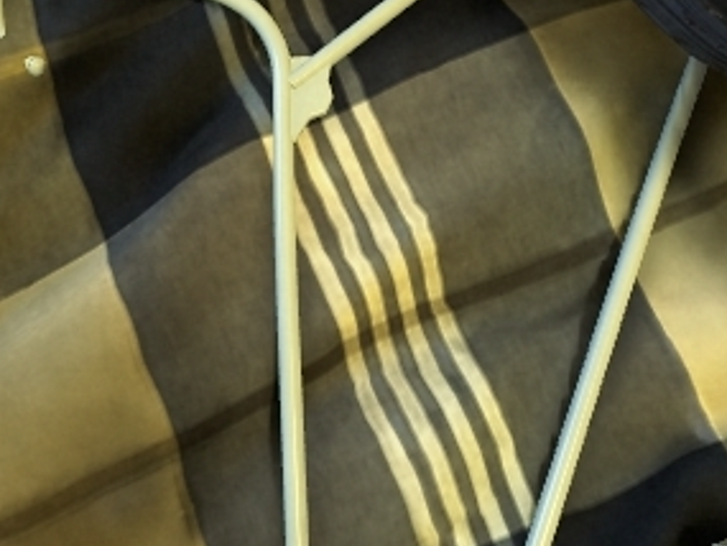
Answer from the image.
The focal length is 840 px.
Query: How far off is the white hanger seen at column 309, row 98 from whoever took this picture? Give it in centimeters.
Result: 27.4
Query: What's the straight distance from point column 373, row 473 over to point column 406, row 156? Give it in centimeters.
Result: 10.1
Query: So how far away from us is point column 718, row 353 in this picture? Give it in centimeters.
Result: 27.8
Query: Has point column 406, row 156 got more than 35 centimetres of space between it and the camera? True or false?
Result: false
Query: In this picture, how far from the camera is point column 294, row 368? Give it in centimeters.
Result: 25.6
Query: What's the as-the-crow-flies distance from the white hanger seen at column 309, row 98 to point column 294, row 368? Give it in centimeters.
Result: 8.8
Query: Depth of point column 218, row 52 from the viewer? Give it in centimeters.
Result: 28.0
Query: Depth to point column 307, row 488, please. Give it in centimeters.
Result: 26.0
